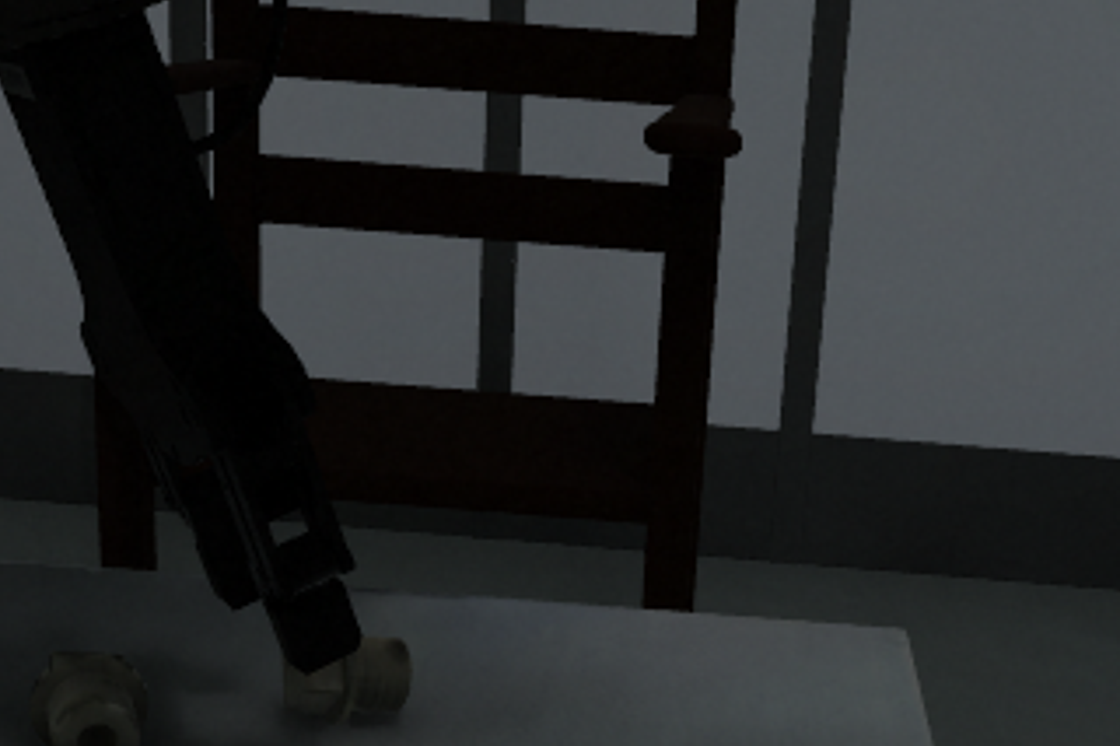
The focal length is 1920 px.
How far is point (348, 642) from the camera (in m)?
0.46
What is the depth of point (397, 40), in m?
1.96
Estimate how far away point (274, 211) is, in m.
2.02
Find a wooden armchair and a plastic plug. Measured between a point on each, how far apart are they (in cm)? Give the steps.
Wooden armchair: at (607, 457), depth ≈ 182.9 cm
Plastic plug: at (103, 737), depth ≈ 45.6 cm
Gap across the image ≈ 21.9 cm
Depth gap = 182.9 - 45.6 = 137.3 cm
Distance = sqrt(gap across the image^2 + depth gap^2) = sqrt(21.9^2 + 137.3^2) = 139.0 cm
